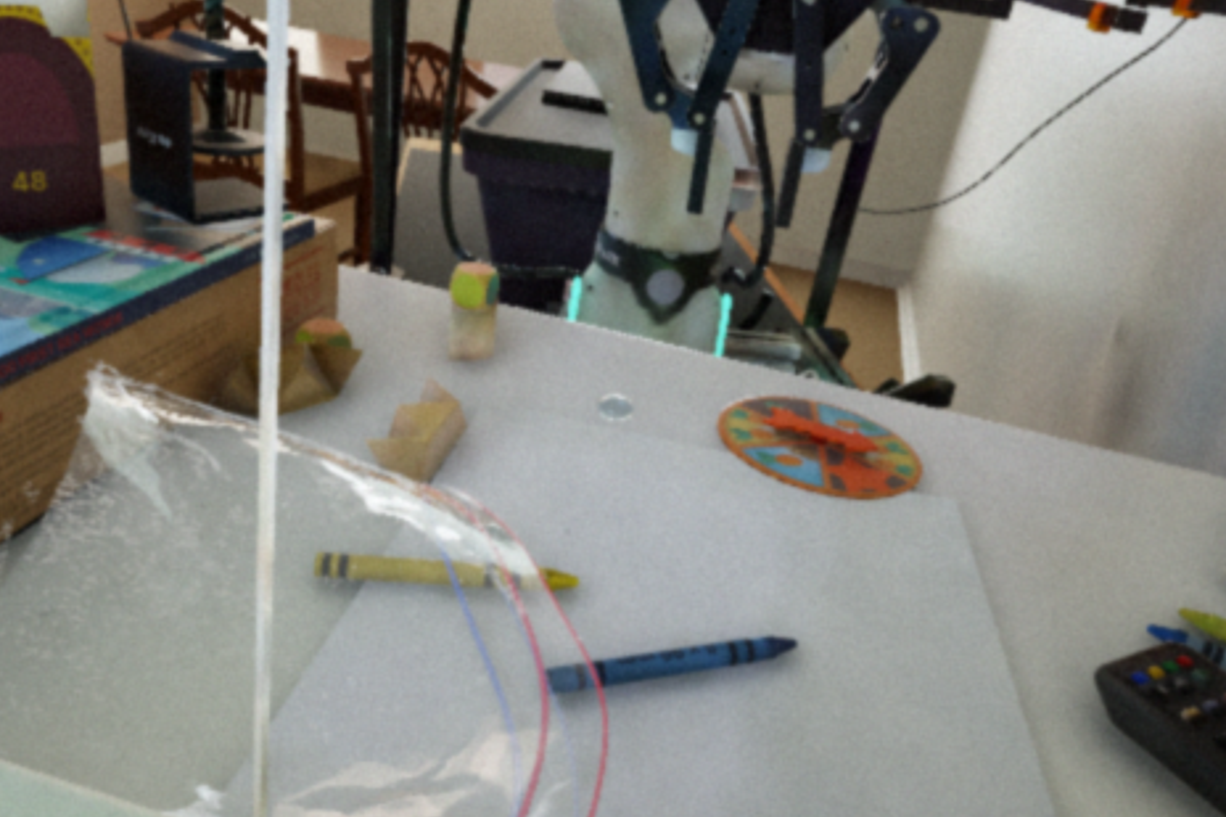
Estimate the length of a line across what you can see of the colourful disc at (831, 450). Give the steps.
Actual size ≈ 9.7 cm
Endpoints: (718, 418), (922, 477)
Apparent size = √((922 - 718)² + (477 - 418)²) = 212 px
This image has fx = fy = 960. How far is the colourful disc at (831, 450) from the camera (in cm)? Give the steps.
Distance from the camera = focal length × actual size / apparent size = 960 × 9.7 / 212 = 43.9 cm
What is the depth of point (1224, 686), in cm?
30.9
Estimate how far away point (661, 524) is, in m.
0.372
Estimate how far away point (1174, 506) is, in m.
0.461
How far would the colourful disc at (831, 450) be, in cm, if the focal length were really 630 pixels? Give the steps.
Distance from the camera = focal length × actual size / apparent size = 630 × 9.7 / 212 = 28.8 cm
